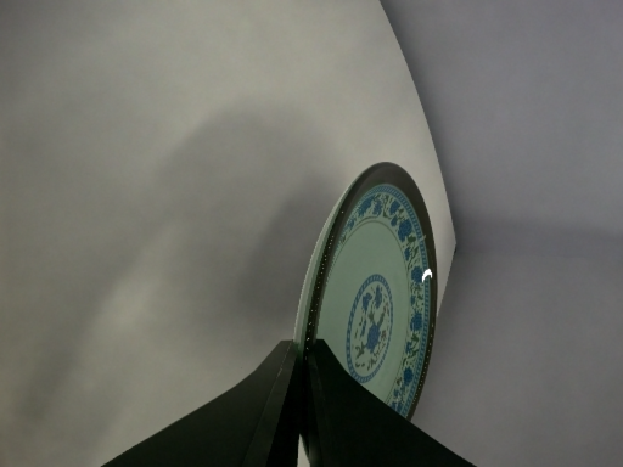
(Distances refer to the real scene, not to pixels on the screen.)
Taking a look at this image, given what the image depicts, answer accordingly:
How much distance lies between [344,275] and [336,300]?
1.1 cm

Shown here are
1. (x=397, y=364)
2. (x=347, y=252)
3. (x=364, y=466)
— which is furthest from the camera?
(x=397, y=364)

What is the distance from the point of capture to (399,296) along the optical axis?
16.7 cm

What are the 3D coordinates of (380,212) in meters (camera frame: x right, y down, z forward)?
(0.033, -0.010, 0.136)

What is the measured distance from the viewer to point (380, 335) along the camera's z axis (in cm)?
14.2

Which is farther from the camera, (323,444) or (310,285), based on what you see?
(310,285)

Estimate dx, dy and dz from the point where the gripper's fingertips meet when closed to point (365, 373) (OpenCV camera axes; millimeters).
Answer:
(28, 22, 47)

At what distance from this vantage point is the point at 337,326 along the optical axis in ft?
0.356

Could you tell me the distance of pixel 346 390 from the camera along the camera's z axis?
0.156 feet

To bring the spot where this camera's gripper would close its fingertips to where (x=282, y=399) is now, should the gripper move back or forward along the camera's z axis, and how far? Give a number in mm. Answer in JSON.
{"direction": "back", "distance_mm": 36}

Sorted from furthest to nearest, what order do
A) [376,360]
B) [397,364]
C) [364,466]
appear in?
1. [397,364]
2. [376,360]
3. [364,466]

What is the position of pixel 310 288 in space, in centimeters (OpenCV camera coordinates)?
(0.0, 1.4, 7.2)

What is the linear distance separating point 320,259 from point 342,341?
52mm

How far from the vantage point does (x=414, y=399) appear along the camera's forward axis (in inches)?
6.15

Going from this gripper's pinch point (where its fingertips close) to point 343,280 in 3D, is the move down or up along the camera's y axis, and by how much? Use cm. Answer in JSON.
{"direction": "up", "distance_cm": 2.7}

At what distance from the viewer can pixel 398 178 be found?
0.423 feet

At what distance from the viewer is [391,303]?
0.155 metres

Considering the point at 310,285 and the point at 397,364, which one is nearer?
the point at 310,285

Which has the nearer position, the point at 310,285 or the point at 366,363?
the point at 310,285

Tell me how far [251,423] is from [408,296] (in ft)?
0.512

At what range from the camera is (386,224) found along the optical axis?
14.6 centimetres

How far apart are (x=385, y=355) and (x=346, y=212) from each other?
0.337 ft

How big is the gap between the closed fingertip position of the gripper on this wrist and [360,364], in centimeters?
5.1

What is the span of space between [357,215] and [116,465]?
0.107 metres

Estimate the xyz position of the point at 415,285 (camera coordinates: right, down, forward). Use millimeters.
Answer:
(67, 33, 179)

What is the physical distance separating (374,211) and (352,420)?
0.102 metres

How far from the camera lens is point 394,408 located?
0.147m
